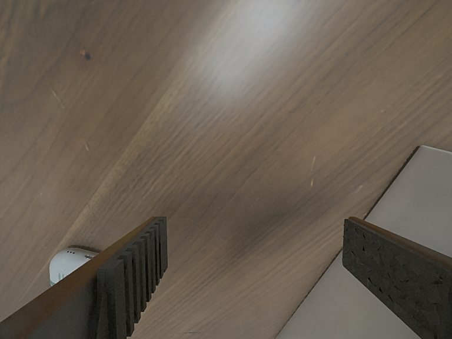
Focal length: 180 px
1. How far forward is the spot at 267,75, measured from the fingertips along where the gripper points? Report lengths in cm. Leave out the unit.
3.0
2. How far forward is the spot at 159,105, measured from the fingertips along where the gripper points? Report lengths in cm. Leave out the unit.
3.7
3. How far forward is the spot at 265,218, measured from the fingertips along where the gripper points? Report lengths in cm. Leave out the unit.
6.1
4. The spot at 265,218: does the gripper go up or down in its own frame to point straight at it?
down
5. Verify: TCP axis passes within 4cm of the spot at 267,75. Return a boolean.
False
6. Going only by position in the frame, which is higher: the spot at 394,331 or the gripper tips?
The gripper tips
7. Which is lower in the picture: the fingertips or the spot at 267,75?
The fingertips
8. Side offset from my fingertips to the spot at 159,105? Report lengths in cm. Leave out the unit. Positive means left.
+5.5
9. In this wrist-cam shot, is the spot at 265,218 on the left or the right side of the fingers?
right
